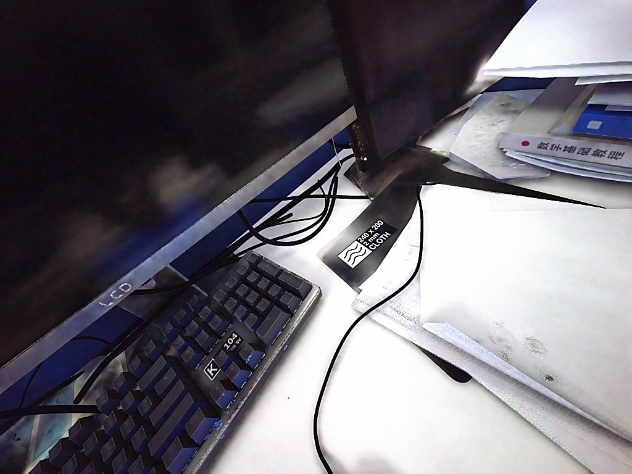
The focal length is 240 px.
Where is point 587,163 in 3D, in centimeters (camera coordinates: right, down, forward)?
(29.3, -8.0, 25.5)

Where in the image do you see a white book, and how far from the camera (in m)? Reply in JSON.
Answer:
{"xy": [540, 113], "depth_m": 0.294}

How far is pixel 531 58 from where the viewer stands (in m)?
0.25

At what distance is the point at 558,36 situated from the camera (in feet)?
0.83

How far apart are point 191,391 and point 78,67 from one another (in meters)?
0.26

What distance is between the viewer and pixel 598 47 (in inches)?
8.81

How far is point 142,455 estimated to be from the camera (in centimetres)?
19.6

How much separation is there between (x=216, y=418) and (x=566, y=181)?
0.45 meters

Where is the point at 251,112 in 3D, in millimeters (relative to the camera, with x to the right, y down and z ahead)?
(-58, -113, 213)

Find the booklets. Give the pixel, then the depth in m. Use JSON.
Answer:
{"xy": [623, 171], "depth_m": 0.239}

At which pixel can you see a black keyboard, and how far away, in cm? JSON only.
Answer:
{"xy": [240, 349], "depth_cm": 24.2}

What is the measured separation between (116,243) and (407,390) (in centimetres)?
26.4

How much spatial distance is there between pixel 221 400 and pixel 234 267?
0.15 m

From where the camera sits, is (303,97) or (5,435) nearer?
(303,97)

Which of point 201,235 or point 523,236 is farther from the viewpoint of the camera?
point 523,236

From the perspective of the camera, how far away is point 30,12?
0.13 meters

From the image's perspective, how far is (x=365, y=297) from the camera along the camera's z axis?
0.26 metres

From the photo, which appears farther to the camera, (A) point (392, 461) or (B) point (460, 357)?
(B) point (460, 357)

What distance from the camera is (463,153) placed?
0.34 meters

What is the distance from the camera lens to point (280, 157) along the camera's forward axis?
24.6cm
